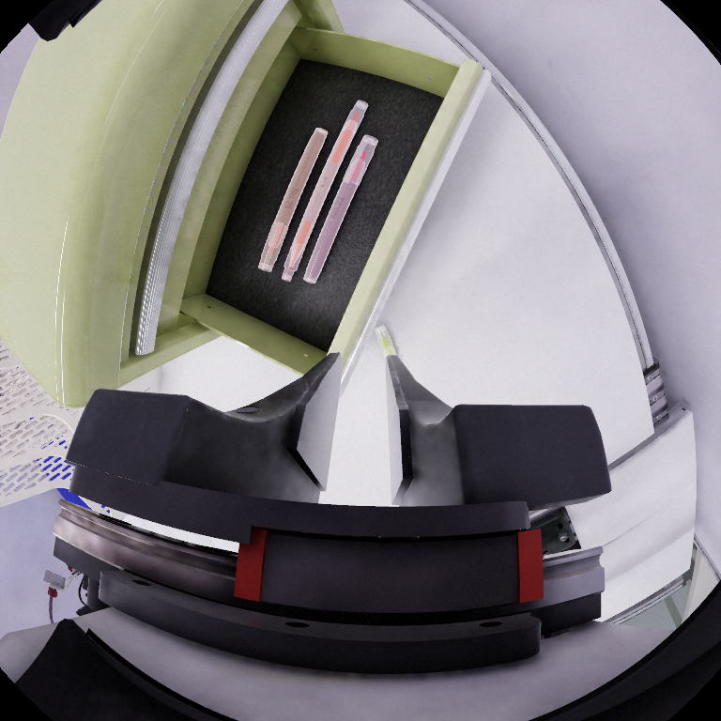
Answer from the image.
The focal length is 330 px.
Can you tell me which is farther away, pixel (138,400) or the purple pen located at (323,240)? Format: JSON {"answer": "purple pen located at (323,240)"}
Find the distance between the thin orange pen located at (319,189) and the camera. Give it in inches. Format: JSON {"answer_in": 8.5}
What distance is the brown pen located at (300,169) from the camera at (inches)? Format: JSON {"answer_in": 8.4}
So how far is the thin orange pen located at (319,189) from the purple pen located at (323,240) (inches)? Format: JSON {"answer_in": 1.6}
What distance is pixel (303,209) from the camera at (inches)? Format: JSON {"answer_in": 9.2}
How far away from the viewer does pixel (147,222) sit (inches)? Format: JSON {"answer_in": 5.0}
